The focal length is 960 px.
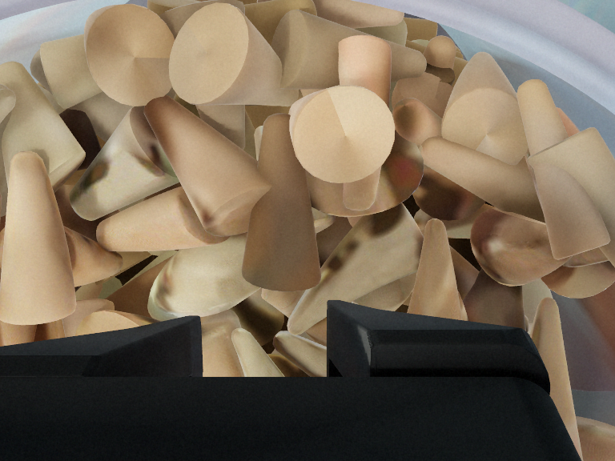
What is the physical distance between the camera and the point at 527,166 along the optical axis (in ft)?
0.720

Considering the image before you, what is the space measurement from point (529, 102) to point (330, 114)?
39mm

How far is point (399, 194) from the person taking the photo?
8.30 inches

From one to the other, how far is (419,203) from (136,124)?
0.238ft

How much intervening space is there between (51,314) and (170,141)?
46mm

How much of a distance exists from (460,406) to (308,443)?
1.6 cm

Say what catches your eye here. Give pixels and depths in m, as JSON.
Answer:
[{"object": "brown cone", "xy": [283, 250], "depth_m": 0.205}]

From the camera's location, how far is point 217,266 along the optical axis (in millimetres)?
229

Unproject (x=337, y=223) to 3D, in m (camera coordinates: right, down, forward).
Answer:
(0.008, -0.002, 0.248)

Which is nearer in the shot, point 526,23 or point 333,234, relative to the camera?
point 526,23

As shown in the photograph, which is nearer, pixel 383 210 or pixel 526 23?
pixel 526 23

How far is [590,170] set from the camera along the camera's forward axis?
0.181 meters

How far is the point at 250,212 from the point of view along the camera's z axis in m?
0.209

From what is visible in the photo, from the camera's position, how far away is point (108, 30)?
21.1cm

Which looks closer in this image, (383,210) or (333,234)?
(383,210)

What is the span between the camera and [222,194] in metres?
0.201

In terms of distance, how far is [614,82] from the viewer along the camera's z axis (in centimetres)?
12.7

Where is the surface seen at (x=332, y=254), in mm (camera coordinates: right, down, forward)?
(6, 6, 227)
